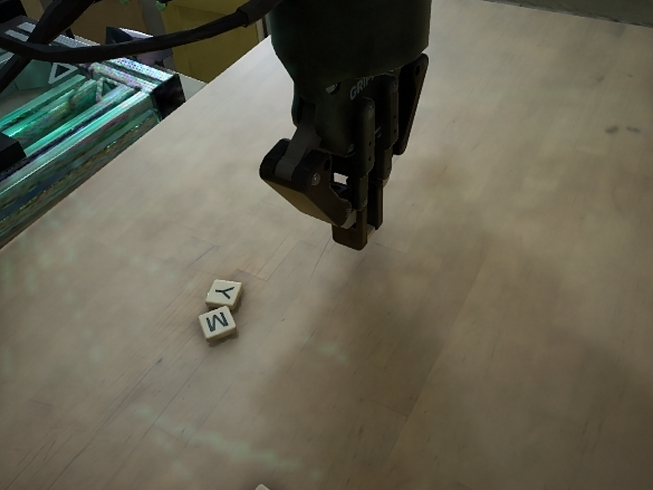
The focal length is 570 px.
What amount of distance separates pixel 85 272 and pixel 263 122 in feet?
0.649

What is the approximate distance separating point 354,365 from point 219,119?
0.894ft

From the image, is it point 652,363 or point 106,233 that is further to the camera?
point 106,233

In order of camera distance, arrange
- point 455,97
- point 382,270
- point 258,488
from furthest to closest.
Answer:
point 455,97 > point 382,270 > point 258,488

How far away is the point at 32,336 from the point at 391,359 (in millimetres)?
216

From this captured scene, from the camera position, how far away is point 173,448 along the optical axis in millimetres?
290

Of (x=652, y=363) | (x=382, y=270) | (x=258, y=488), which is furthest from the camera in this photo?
(x=382, y=270)

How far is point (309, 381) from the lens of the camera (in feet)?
1.025

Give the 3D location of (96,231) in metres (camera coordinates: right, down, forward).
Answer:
(-0.165, -0.010, 0.405)

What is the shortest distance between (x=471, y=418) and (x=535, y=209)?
169 millimetres

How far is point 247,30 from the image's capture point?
127.5cm

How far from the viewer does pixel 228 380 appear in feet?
1.036

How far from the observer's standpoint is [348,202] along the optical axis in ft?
0.980

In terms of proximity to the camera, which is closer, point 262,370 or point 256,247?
point 262,370

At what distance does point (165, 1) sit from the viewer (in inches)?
10.12

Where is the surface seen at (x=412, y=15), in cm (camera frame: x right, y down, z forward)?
(3.5, -9.5, 23.3)

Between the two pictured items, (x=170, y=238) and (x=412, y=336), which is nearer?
(x=412, y=336)

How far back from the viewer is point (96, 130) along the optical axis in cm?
54.4

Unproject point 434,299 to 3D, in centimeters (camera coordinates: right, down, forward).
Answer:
(6.6, 3.3, 34.6)

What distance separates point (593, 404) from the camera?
294mm

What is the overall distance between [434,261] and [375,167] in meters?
0.079

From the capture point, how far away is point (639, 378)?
30.3 centimetres
